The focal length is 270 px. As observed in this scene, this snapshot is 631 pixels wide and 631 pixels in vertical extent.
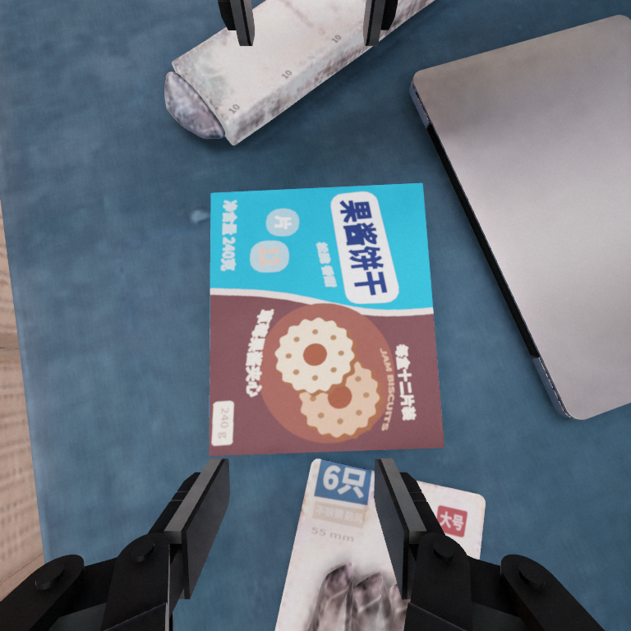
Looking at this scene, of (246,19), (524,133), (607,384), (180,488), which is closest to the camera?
(180,488)

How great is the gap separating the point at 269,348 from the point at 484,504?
187 millimetres

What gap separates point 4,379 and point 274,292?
31.27 inches

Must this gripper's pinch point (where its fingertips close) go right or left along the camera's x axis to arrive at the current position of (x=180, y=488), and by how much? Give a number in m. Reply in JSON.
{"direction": "left", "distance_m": 0.044}

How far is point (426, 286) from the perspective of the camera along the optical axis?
169 millimetres

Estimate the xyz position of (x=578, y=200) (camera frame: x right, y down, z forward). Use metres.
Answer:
(0.208, -0.091, 0.215)

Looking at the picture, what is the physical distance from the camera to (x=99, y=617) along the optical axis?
6.4 cm

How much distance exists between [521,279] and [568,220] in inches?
2.50

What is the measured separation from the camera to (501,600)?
0.065 metres

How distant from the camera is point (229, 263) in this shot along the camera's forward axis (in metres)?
0.171

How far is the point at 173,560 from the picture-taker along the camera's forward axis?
0.246 feet

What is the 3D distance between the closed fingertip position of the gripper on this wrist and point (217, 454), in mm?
62

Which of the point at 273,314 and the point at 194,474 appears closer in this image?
the point at 194,474

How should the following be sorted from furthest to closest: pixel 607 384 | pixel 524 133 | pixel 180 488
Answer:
pixel 524 133
pixel 607 384
pixel 180 488

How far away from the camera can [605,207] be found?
0.215m

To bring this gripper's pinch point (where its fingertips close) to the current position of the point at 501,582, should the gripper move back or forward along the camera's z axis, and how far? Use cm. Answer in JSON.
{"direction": "back", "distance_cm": 4.9}

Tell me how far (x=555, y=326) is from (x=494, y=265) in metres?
0.060

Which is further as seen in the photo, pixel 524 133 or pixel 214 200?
pixel 524 133

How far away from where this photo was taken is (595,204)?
21.5 cm

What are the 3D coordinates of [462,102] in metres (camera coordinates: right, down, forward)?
(0.124, -0.180, 0.230)

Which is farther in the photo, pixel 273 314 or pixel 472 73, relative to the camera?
pixel 472 73

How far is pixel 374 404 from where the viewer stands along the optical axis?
0.157 metres

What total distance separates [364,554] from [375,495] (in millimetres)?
112

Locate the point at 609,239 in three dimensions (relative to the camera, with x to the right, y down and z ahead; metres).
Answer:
(0.226, -0.058, 0.210)

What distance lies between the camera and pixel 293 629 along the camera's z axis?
7.05 inches

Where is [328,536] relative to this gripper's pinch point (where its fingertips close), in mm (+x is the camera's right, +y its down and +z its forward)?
(15, 83, 73)

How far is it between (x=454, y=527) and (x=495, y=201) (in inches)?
9.52
